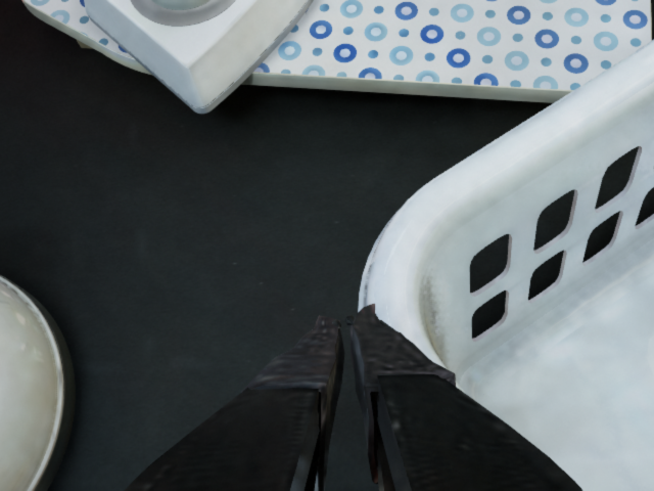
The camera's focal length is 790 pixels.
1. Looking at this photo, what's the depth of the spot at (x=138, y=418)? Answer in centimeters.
30.5 cm
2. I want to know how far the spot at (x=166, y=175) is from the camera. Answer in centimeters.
34.8 cm
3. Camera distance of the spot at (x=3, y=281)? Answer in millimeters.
320 mm
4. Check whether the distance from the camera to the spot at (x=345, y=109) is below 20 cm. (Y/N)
N
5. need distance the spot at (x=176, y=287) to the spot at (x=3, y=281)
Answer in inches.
2.7 in
